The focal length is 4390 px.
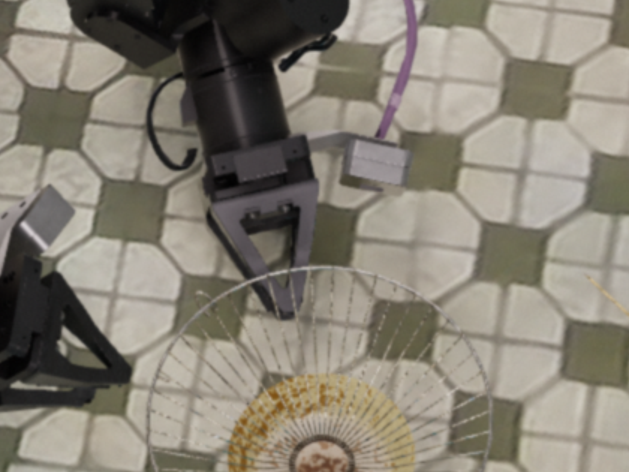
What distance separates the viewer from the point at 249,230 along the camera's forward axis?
9.057ft

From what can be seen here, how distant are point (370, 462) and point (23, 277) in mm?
267

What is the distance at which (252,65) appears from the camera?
8.969 ft

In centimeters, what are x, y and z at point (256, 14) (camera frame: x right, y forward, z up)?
(-3.5, 268.7, 13.5)

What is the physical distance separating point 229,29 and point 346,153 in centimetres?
10.7

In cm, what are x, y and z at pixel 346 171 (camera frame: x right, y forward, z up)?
(2.0, 272.5, 4.0)

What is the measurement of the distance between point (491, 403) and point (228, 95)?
25.9 cm

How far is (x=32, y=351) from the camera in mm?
2568

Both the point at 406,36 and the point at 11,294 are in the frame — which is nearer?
the point at 11,294

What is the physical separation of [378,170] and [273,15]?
0.405 ft

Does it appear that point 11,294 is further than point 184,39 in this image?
No

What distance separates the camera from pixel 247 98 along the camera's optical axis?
2728mm

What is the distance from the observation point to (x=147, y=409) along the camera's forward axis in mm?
2656

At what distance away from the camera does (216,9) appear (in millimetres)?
2699

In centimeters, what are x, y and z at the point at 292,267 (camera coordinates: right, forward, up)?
(-1.3, 271.8, -1.9)

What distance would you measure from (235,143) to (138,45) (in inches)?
3.36

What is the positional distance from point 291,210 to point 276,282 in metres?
0.046

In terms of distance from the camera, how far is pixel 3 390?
2623mm

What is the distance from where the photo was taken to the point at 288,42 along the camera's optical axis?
269.3 centimetres

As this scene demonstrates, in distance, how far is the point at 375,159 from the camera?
2726 mm
